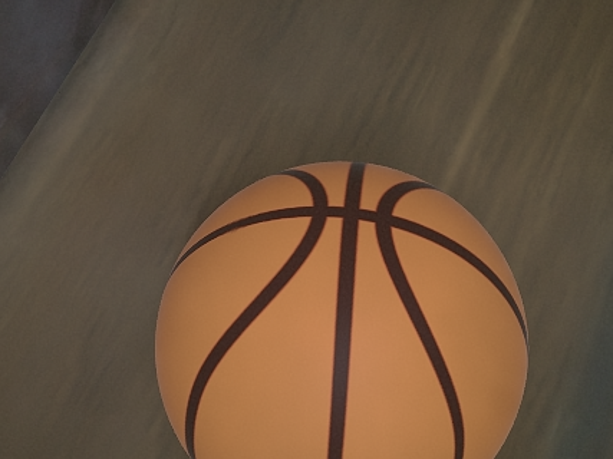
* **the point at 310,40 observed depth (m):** 0.46
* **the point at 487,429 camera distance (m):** 0.29
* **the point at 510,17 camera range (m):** 0.46
